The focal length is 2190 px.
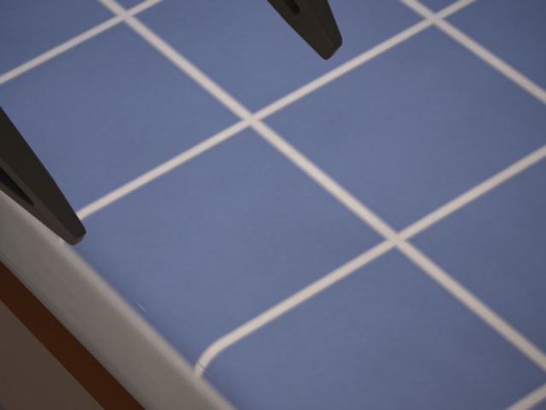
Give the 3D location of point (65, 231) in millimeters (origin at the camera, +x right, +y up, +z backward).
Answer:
(-56, -7, -593)

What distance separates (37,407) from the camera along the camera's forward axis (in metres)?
1.609

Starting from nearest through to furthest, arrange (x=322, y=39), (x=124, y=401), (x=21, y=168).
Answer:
1. (x=21, y=168)
2. (x=322, y=39)
3. (x=124, y=401)

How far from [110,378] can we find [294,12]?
0.878 metres

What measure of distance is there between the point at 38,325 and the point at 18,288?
43mm

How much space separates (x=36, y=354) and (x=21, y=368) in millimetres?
56

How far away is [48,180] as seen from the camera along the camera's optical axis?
23.02 inches

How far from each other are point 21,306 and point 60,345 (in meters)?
0.052

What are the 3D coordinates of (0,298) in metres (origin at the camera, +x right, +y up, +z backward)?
(-0.193, -0.066, -1.551)

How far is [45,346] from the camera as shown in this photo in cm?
151.1

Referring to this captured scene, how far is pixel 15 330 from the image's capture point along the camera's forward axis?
5.099ft

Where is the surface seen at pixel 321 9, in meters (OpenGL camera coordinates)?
(0.014, 0.055, -0.615)

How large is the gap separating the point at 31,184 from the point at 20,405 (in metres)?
1.084

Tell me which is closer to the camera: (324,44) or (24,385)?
(324,44)

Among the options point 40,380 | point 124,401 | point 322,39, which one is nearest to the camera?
point 322,39

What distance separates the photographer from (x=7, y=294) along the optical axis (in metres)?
1.553

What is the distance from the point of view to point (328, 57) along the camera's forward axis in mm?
628

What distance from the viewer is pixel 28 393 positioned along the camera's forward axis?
1.610 m

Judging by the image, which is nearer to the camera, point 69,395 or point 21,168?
point 21,168

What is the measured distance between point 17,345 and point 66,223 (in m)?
0.995

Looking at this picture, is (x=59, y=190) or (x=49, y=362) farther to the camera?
(x=49, y=362)

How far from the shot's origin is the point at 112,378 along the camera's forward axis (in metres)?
1.481

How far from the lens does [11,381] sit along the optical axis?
1635 millimetres
